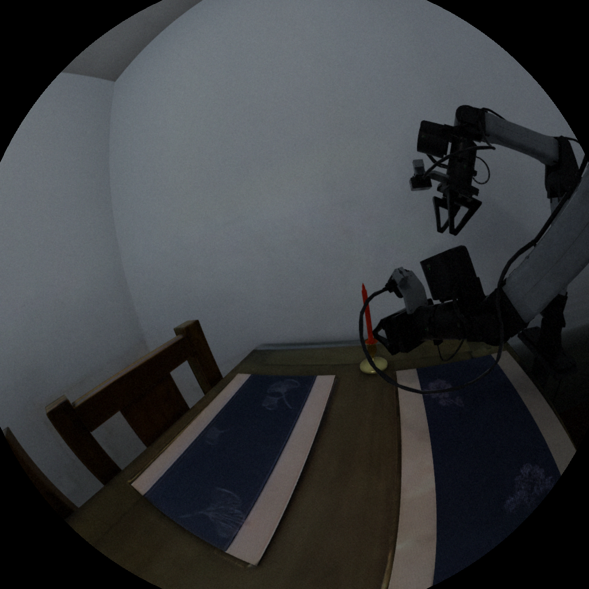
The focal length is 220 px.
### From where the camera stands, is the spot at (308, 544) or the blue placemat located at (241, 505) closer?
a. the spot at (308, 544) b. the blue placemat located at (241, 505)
a.

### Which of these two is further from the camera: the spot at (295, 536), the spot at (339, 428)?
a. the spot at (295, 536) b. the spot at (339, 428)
b.

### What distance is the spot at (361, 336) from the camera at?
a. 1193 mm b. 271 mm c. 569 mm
b.

